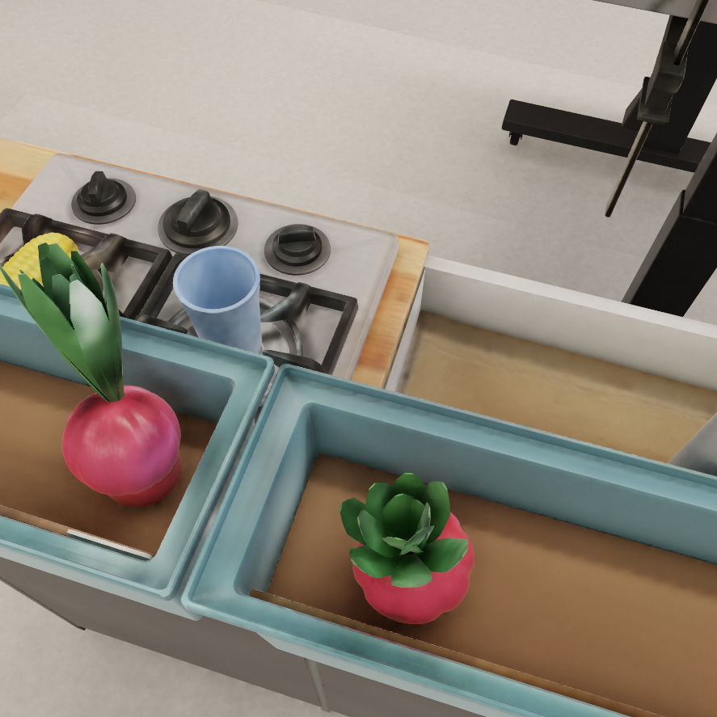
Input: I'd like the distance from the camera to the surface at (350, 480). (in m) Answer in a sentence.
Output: Seen from the camera, the surface at (350, 480) lies at a depth of 0.313 m.
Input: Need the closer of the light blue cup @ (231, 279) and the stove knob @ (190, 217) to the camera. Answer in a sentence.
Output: Weighing the light blue cup @ (231, 279) against the stove knob @ (190, 217) for camera distance, the nearer is the light blue cup.
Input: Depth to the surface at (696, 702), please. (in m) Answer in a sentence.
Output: The z-distance from the camera to the surface at (696, 702) is 0.264 m.
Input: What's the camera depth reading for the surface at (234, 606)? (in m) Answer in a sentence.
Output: The image puts the surface at (234, 606) at a depth of 0.242 m.
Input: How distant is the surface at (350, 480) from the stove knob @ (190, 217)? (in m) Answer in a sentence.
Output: The stove knob @ (190, 217) and the surface at (350, 480) sit about 0.277 m from each other.
